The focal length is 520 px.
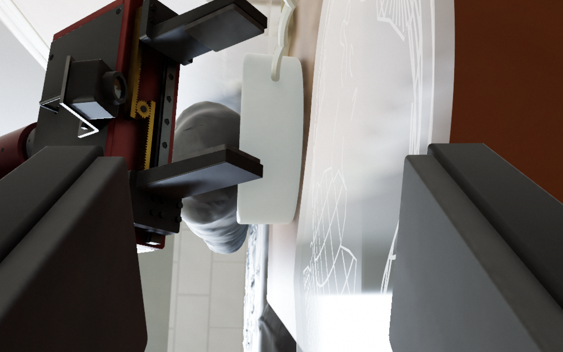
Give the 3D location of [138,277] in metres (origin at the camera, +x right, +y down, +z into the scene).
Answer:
(-0.018, 0.013, 0.066)

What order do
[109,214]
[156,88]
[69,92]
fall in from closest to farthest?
[109,214], [69,92], [156,88]

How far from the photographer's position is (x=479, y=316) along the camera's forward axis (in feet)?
0.128

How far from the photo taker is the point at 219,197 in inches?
32.92

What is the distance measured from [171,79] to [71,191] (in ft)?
0.927

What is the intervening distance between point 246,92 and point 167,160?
0.068 meters

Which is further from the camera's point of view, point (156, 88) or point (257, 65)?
point (156, 88)

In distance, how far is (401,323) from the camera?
6.3 cm

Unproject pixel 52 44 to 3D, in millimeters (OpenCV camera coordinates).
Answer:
(-156, -89, 356)

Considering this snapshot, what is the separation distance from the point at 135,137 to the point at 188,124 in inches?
21.10

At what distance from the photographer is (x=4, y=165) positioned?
1.173 ft

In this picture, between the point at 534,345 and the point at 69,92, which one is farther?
the point at 69,92

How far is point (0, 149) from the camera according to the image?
1.180 ft

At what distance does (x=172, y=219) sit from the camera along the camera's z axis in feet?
0.954

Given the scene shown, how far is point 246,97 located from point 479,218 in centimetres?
23.5

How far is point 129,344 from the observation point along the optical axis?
2.41 inches

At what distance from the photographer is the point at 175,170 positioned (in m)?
0.258
